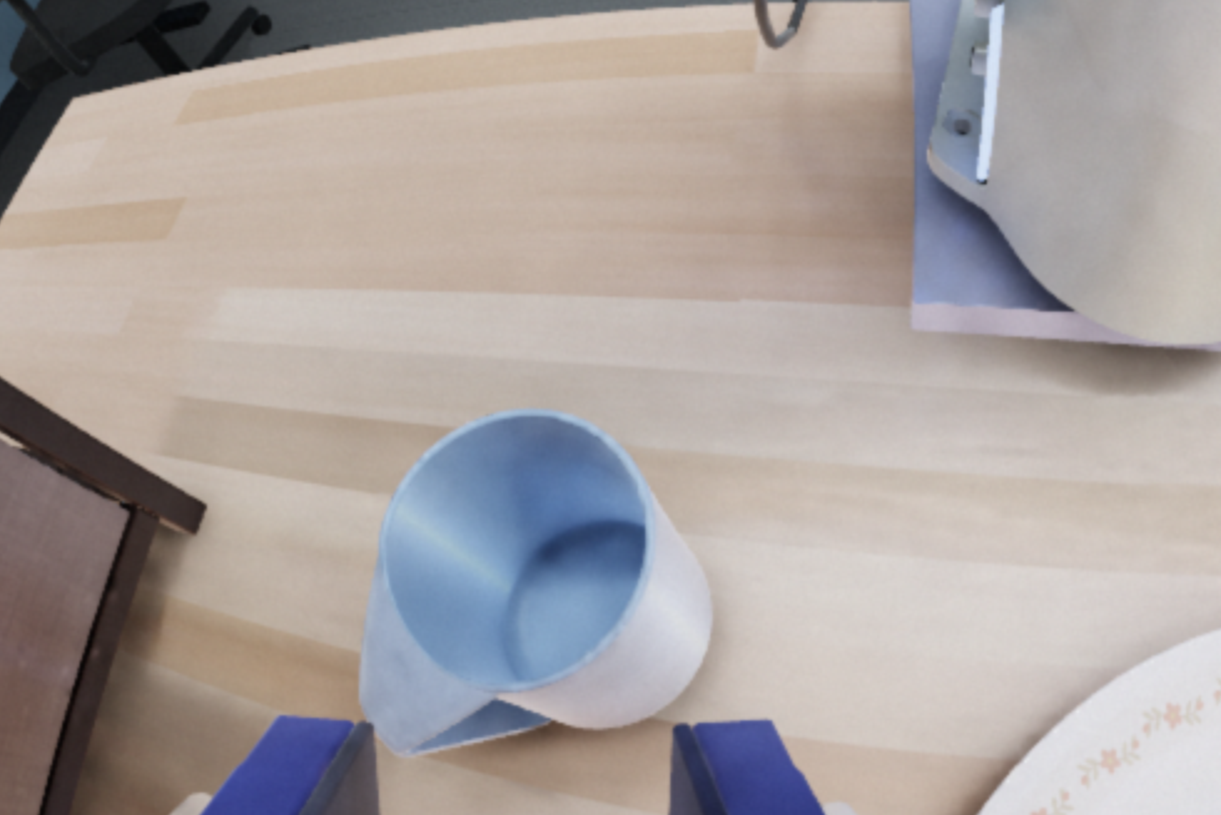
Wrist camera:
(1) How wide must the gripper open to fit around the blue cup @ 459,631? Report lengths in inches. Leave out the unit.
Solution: 3.7
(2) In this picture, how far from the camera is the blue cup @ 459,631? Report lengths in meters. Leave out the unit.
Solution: 0.269
